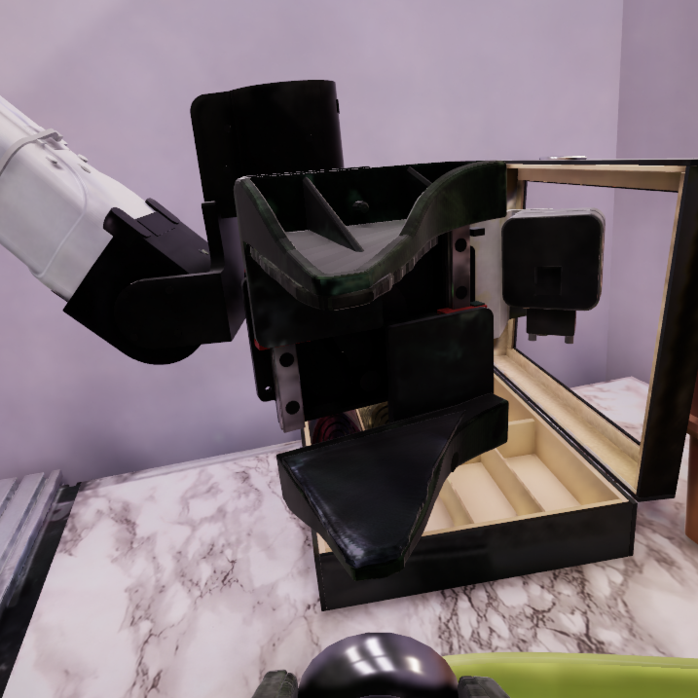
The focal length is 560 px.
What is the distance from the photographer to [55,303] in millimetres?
634

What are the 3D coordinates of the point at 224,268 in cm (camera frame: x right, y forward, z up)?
(-6.2, 28.0, 4.0)

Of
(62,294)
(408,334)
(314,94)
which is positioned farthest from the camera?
(62,294)

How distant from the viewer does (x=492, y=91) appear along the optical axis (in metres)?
0.687

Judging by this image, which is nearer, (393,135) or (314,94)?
(314,94)

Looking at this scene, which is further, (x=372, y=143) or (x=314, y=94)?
(x=372, y=143)

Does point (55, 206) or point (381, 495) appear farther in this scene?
point (55, 206)

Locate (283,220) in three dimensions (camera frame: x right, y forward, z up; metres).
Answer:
(-0.022, 0.188, 0.043)

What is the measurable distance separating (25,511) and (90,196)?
1.571ft

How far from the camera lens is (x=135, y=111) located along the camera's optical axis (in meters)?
0.605

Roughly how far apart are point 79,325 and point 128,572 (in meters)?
0.297

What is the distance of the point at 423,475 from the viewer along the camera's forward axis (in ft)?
0.599

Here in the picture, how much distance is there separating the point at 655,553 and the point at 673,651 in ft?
0.319

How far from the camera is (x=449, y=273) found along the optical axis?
236 millimetres

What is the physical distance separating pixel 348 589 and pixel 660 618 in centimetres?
21.9

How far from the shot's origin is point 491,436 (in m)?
0.237

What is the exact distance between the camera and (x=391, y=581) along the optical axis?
42.4 cm

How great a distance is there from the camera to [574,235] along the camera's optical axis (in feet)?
0.769

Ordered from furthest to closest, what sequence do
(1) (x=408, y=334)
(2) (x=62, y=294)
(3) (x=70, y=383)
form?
(3) (x=70, y=383)
(2) (x=62, y=294)
(1) (x=408, y=334)

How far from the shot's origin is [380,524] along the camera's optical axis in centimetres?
15.8

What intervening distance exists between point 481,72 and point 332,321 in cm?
59.3

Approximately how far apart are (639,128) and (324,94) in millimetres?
597

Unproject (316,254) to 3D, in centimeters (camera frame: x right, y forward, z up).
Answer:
(-0.9, 15.4, 2.6)
